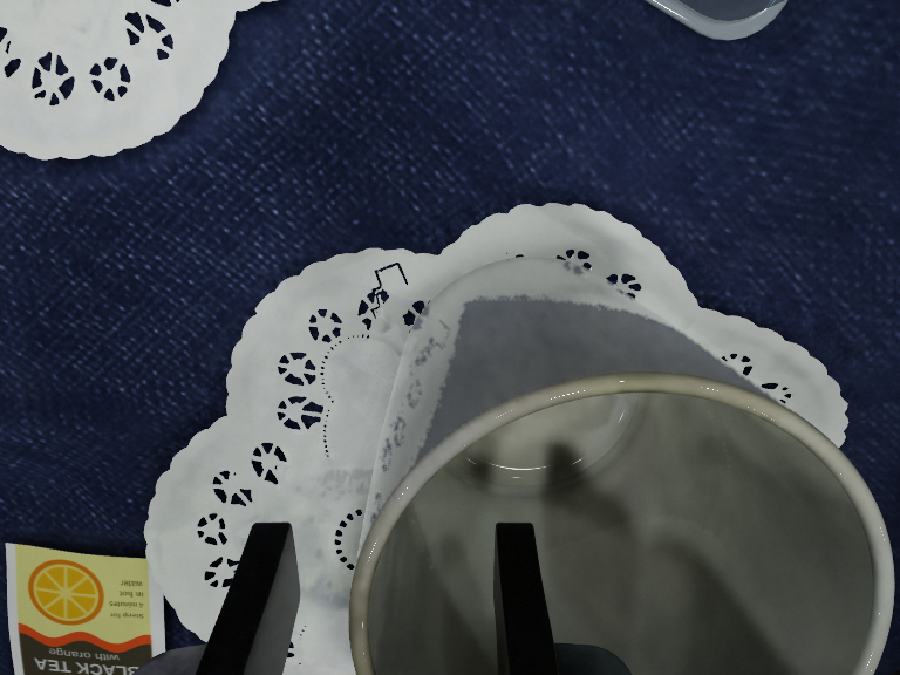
sideways and vertical correction to aim the gripper at point [478, 68], in cm? Answer: Jog 1.9 cm right and 8.1 cm up.
sideways and vertical correction to aim the gripper at point [28, 2], in cm? Answer: Jog 10.9 cm left and 9.9 cm up.
Sideways, where's point [884, 416] compared to the fingertips, in cm? Answer: Approximately 16.4 cm right.
